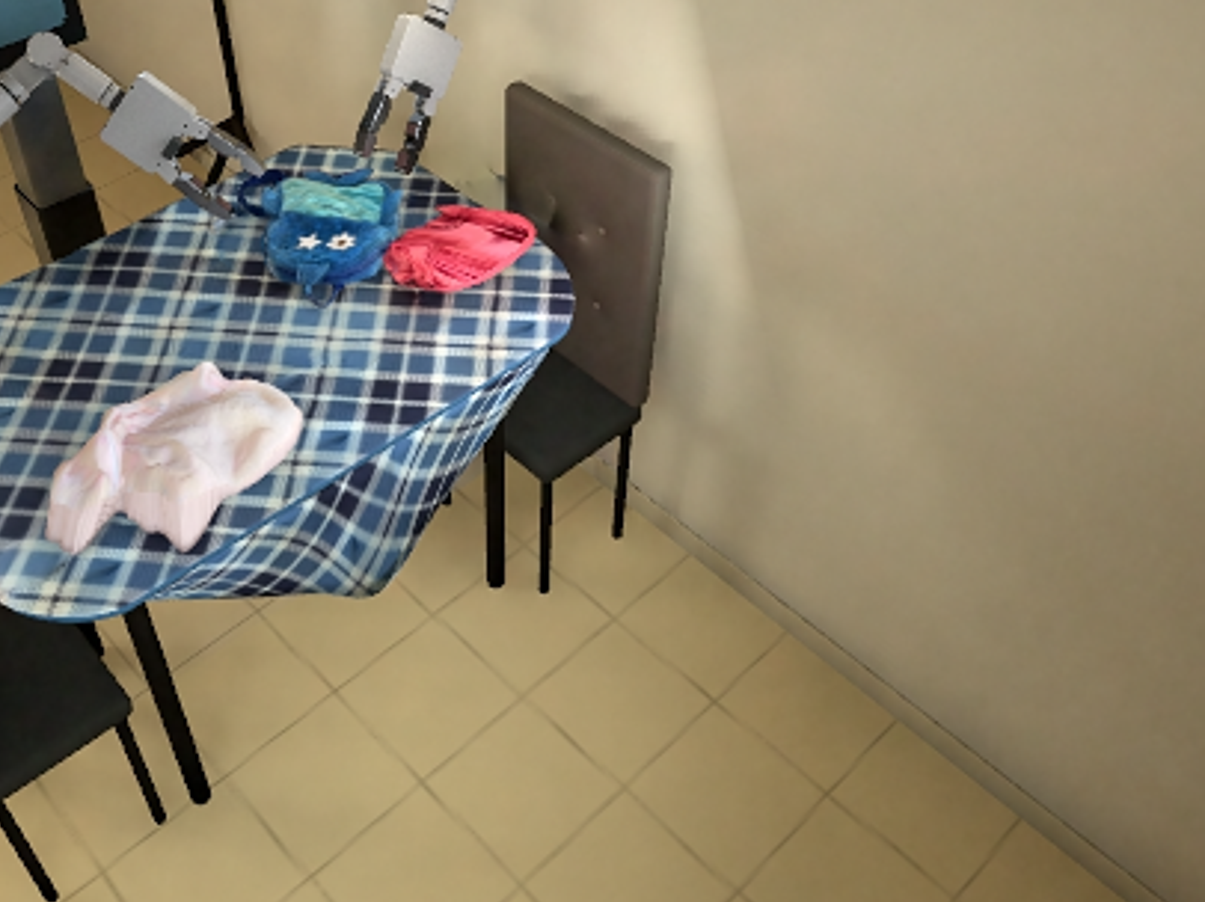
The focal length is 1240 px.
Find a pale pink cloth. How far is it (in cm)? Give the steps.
Location: (200, 419)
Opposite edges: (71, 553), (251, 379)
Span in pixels = √((251 − 71)² + (553 − 379)²) = 250 px
Physical span ≈ 42.9 cm
Distance from the camera = focal length × physical span / span in pixels = 1240 × 42.9 / 250 = 212.8 cm
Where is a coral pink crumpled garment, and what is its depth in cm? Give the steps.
Location: (431, 250)
Opposite edges: (388, 247), (528, 247)
Span in pixels = 528 − 388 = 140 px
Physical span ≈ 27.5 cm
Distance from the camera = focal length × physical span / span in pixels = 1240 × 27.5 / 140 = 243.6 cm
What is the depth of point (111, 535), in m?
1.950
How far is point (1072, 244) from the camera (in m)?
1.803
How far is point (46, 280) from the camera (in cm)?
241.5
